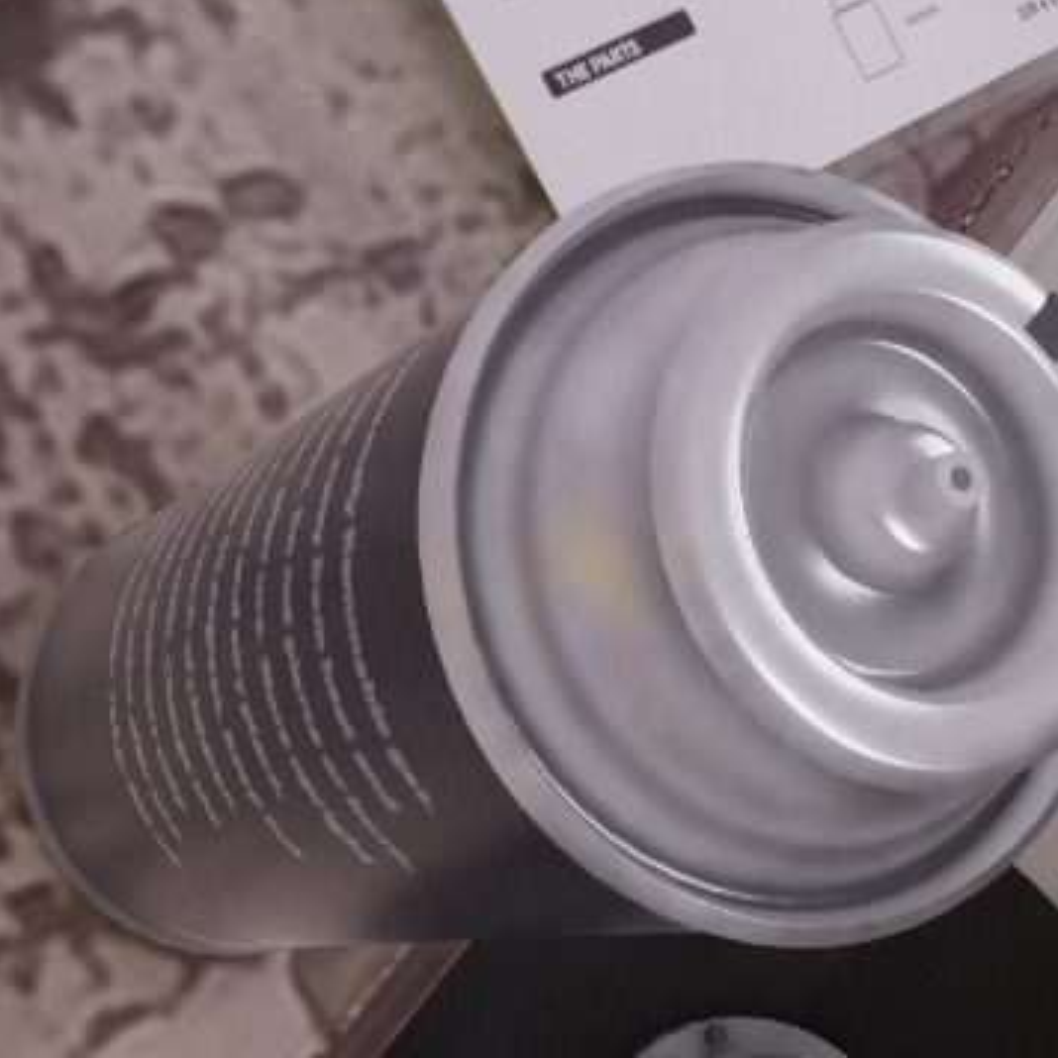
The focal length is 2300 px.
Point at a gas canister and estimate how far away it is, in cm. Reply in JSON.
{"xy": [640, 613], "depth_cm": 16.9}
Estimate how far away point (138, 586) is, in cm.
26.8
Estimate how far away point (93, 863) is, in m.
0.297
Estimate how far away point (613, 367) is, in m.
0.177
